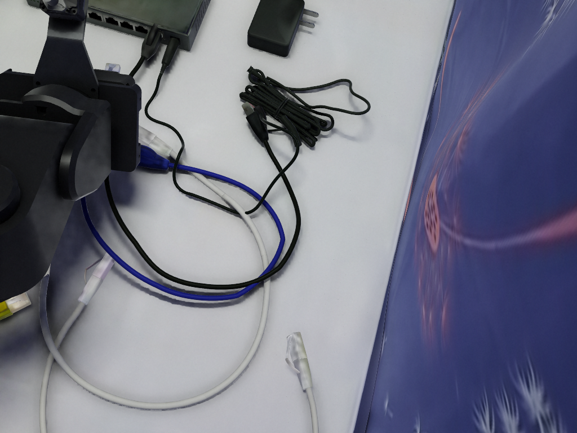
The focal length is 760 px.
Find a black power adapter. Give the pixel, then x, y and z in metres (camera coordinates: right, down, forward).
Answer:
[275, 36], at (-0.012, -0.161, 0.676)

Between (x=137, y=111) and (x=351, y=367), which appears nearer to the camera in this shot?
(x=137, y=111)

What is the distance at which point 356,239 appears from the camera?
0.632 meters

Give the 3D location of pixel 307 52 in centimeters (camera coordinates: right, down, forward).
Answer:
(1.8, -15.1, 69.6)

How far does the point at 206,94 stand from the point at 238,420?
28.4 cm

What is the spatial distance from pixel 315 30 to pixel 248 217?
20.1 cm

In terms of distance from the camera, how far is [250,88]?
0.665m

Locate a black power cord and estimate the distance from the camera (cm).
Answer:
(173, 172), 63.1 cm

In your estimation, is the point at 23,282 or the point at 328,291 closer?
the point at 23,282

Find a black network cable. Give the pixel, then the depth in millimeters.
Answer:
(135, 244), 586 millimeters

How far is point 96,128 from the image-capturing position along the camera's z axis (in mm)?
497

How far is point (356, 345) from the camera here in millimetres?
599

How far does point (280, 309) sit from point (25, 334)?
0.199 meters

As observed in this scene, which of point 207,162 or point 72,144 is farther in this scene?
point 207,162

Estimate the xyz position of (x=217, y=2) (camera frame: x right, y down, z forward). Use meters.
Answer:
(-0.066, -0.201, 0.710)

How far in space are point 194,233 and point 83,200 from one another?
93 millimetres

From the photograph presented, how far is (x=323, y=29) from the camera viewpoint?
2.317 ft

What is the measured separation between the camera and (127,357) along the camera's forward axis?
585 millimetres

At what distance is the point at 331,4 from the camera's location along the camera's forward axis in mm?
717

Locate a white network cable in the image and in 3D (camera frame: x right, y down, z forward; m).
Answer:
(228,380), at (-0.046, 0.126, 0.577)

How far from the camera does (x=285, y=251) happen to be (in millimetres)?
624

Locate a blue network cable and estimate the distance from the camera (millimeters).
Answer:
(117,257), 579 millimeters
